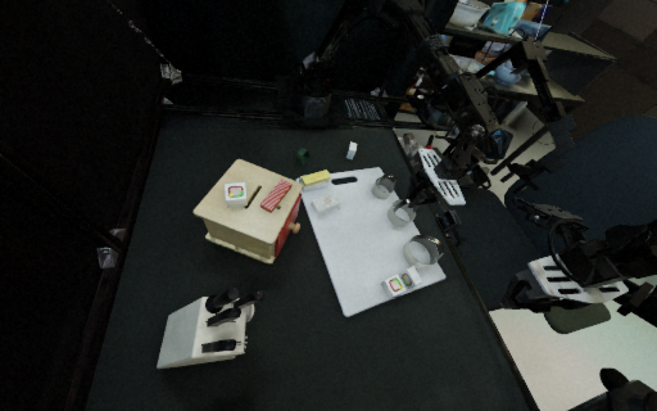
<question>Measured from the camera, is the large biscuit cutter near (x=429, y=245) farther than the toy knife near (x=227, y=344)? Return a boolean.</question>
<answer>true</answer>
<question>I want to know how far the point at (x=553, y=104) is from the camera. Use centimeters. Roughly is fine.</question>
<answer>59</answer>
<question>The point at (x=132, y=272) is how far from the camera (centimeters)? Roughly is fine.</question>
<answer>42</answer>
